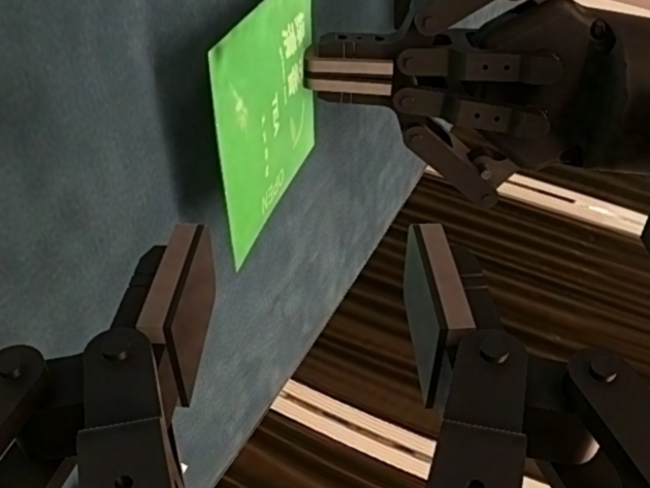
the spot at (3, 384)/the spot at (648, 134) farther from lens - The spot at (648, 134).
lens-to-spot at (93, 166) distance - 17 centimeters.
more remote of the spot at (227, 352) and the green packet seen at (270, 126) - The spot at (227, 352).
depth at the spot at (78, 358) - 10 centimeters.
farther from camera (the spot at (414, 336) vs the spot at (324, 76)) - The spot at (324, 76).
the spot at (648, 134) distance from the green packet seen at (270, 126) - 16 centimeters.
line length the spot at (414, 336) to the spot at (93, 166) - 11 centimeters.
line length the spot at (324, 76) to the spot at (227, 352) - 14 centimeters.
